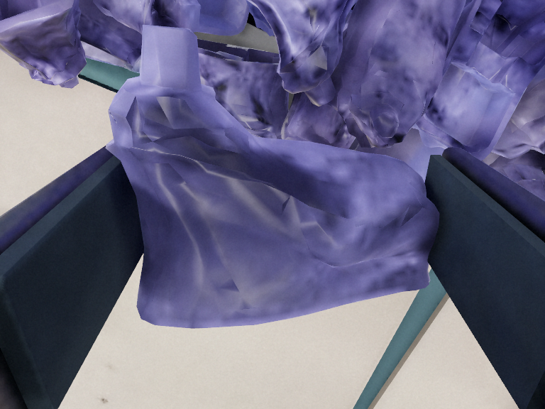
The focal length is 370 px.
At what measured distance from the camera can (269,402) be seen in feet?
0.703

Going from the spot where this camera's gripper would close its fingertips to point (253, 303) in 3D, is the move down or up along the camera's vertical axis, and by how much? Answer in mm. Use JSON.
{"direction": "down", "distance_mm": 20}

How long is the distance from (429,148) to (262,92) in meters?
0.076

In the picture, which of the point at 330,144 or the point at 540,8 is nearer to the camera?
the point at 540,8

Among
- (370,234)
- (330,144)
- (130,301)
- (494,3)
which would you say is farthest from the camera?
(130,301)

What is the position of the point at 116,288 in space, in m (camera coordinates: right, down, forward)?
(-0.028, 0.015, 0.066)

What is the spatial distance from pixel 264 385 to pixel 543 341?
19.2cm

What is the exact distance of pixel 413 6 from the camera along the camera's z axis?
114mm

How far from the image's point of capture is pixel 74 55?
0.409ft

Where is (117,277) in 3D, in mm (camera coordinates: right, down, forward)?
(-28, 13, 67)

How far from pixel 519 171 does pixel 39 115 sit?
226 millimetres

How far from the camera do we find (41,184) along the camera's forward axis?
0.578 ft

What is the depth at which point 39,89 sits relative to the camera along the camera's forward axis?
0.166m

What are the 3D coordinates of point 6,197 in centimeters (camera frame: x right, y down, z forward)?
(-12.6, -0.4, 17.7)

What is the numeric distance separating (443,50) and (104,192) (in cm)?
11.5

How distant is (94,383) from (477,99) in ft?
0.751

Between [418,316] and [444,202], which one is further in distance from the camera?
[418,316]

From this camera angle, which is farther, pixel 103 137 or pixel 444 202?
pixel 103 137

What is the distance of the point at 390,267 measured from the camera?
73 mm

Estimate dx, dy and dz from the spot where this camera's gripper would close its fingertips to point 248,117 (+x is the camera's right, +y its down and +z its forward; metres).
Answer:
(-0.012, -0.034, 0.073)

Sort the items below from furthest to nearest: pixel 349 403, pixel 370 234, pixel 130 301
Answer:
pixel 349 403, pixel 130 301, pixel 370 234

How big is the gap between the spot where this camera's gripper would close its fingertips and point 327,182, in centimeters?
1.6

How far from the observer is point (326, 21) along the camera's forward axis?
0.362 feet

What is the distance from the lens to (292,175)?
65 millimetres

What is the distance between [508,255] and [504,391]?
228 millimetres

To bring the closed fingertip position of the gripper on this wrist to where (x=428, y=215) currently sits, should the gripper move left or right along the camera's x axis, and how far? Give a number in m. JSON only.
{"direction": "right", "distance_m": 0.027}

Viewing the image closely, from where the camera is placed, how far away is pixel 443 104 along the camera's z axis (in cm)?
13.3
